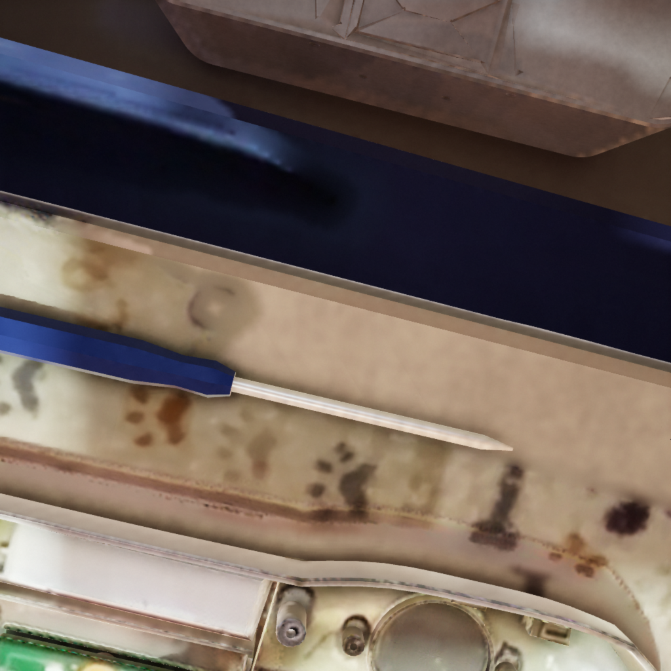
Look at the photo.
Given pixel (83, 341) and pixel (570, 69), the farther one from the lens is pixel (570, 69).
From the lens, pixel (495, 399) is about 0.140 m away.
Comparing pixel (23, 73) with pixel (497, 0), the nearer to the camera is pixel (23, 73).
